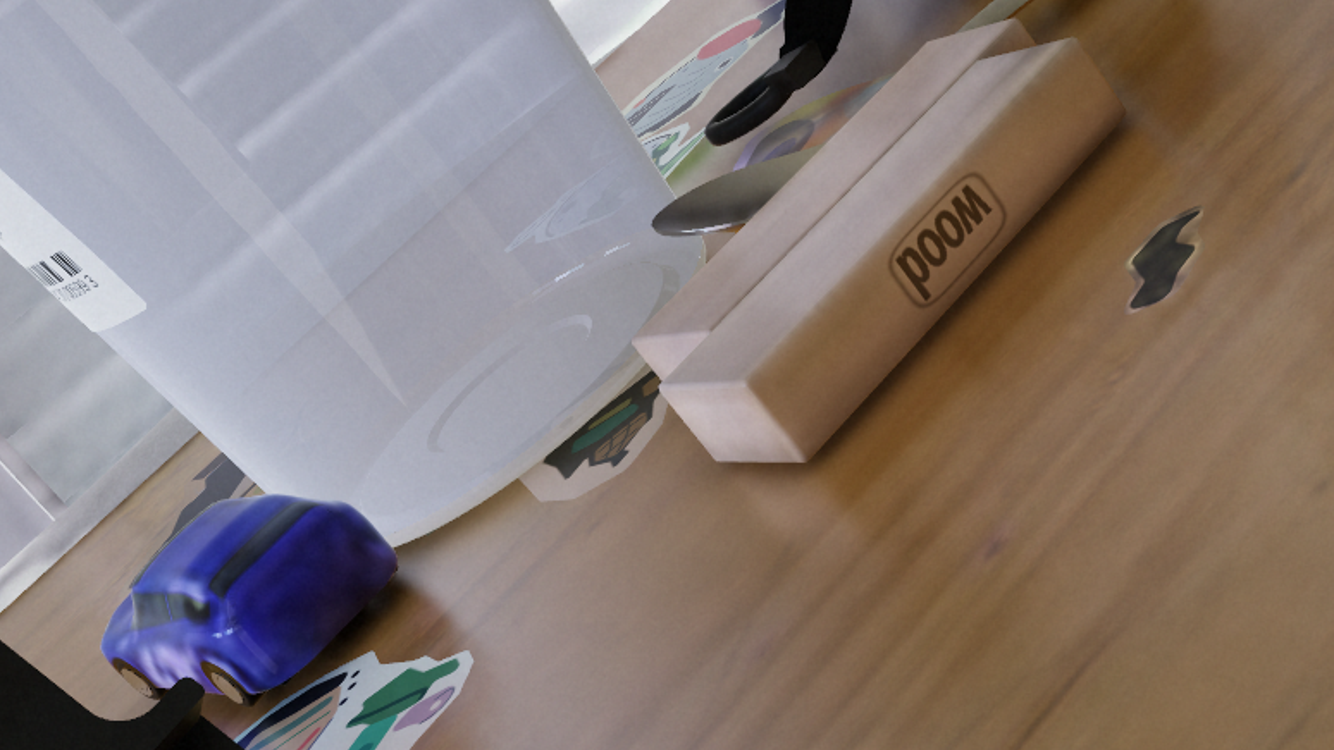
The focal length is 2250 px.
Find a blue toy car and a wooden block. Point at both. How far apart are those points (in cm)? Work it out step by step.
Blue toy car: at (228, 613), depth ≈ 34.2 cm
Wooden block: at (983, 172), depth ≈ 31.3 cm
Offset in the image plane ≈ 13.0 cm
Depth offset = 34.2 - 31.3 = 2.9 cm
Total distance = √(offset in the image plane² + depth offset²) = √(13.0² + 2.9²) = 13.3 cm
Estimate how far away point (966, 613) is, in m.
0.237
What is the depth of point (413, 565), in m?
0.365
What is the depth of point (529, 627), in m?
0.311
